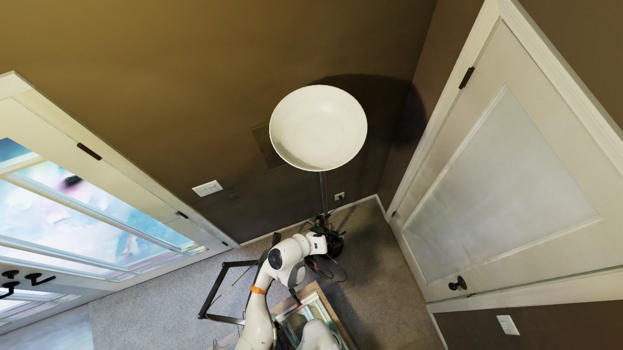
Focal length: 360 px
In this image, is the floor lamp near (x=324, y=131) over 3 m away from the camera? no
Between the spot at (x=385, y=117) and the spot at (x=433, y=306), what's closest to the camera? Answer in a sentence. From the camera's viewpoint, the closer of the spot at (x=385, y=117) and the spot at (x=433, y=306) is the spot at (x=385, y=117).
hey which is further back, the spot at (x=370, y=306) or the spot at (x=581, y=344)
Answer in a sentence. Of the pair the spot at (x=370, y=306) and the spot at (x=581, y=344), the one farther out is the spot at (x=370, y=306).
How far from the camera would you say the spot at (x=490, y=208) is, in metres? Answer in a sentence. Seen from the camera, the spot at (x=490, y=208) lies at a depth of 1.26 m.
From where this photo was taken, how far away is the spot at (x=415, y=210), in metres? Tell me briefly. The depth of the spot at (x=415, y=210) is 2.04 m.
